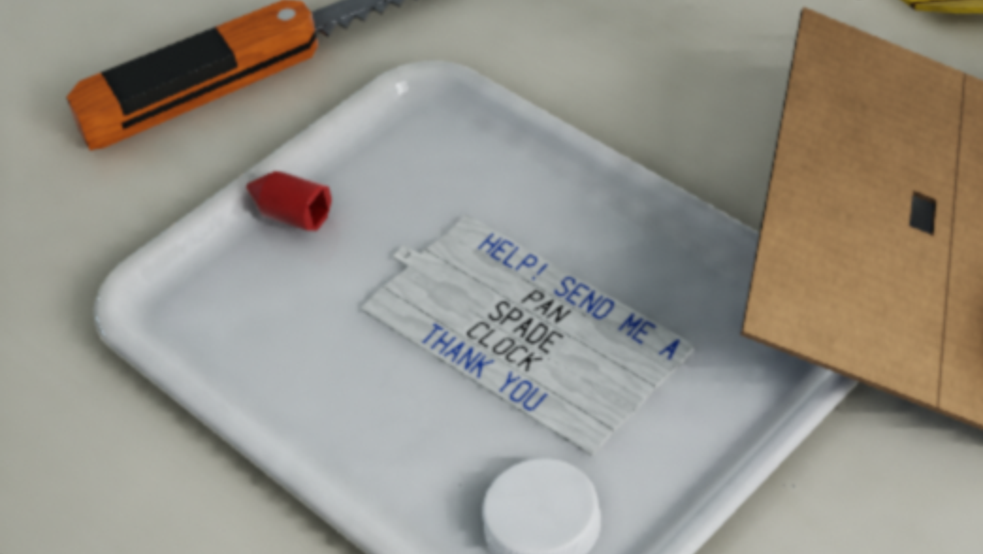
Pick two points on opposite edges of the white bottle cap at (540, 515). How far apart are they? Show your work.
Physical span ≈ 3.9 cm
Edge pixels: (483, 525), (598, 506)
Span in the image = √((598 − 483)² + (525 − 506)²) = 117 px
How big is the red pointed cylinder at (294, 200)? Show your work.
Physical span ≈ 3.6 cm
Edge pixels: (246, 184), (329, 212)
Span in the image = √((329 − 246)² + (212 − 184)²) = 88 px
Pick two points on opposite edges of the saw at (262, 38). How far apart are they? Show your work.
Physical span ≈ 2.8 cm
Edge pixels: (252, 13), (277, 71)
Span in the image = √((277 − 252)² + (71 − 13)²) = 63 px
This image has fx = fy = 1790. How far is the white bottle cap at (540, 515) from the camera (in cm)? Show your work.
Distance from the camera = focal length × physical span ÷ span in the image = 1790 × 3.9 ÷ 117 = 59.7 cm
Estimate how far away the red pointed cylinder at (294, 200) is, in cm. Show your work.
Distance from the camera = focal length × physical span ÷ span in the image = 1790 × 3.6 ÷ 88 = 73.2 cm
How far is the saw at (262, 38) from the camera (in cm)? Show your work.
Distance from the camera = focal length × physical span ÷ span in the image = 1790 × 2.8 ÷ 63 = 79.6 cm
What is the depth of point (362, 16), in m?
0.818
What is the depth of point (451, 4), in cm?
83.5
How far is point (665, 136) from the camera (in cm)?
76.0
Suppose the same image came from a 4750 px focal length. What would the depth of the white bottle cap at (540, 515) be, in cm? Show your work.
Distance from the camera = focal length × physical span ÷ span in the image = 4750 × 3.9 ÷ 117 = 158.3 cm
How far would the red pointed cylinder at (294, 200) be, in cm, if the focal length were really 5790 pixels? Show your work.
Distance from the camera = focal length × physical span ÷ span in the image = 5790 × 3.6 ÷ 88 = 236.9 cm
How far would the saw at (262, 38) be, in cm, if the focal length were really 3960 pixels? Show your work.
Distance from the camera = focal length × physical span ÷ span in the image = 3960 × 2.8 ÷ 63 = 176.0 cm
